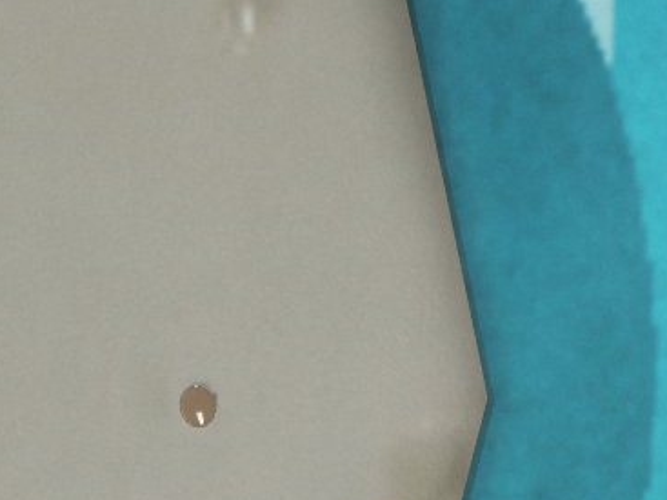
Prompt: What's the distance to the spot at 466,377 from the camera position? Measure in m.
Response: ~0.25 metres

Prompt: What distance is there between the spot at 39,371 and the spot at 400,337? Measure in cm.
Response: ~5 centimetres

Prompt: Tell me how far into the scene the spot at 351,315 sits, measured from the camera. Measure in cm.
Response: ~26 centimetres

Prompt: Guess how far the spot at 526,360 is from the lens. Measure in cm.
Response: ~25 centimetres

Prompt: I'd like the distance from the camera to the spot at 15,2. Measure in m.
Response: ~0.26 metres

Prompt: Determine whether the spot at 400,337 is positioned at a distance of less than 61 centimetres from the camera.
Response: Yes

